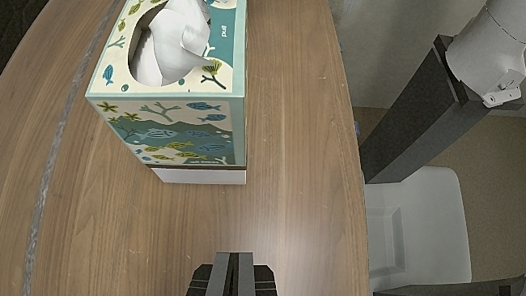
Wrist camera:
hmm, the teal tissue box at (x=195, y=120)... left of my hand or right?
left

Estimate depth: the teal tissue box at (x=195, y=120). (in cm) Digits only.
19.8

sideways and vertical correction to aim the gripper at the point at (x=176, y=20)? (in cm) Digits only. Count right and down as positive.
(-3.4, -11.0)

Fingertips to the point at (x=85, y=221): how far? (in cm) Digits only.
32.7

